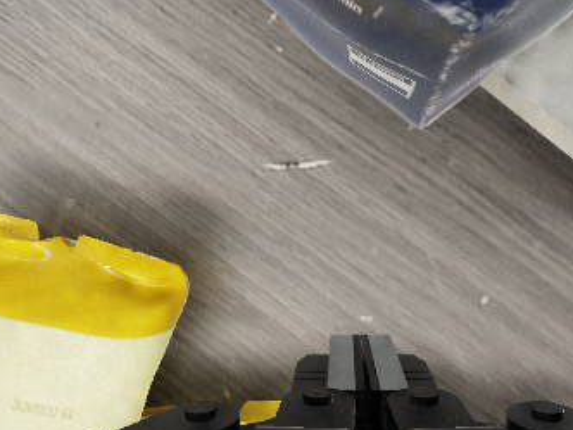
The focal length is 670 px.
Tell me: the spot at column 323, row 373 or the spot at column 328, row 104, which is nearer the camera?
spot at column 323, row 373
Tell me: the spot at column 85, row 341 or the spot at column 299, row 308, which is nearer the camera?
spot at column 85, row 341
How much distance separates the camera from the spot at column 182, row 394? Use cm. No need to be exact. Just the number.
24
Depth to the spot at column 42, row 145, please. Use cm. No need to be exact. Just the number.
26
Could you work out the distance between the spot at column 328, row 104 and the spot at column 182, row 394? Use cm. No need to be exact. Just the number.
12
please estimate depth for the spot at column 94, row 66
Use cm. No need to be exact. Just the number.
26
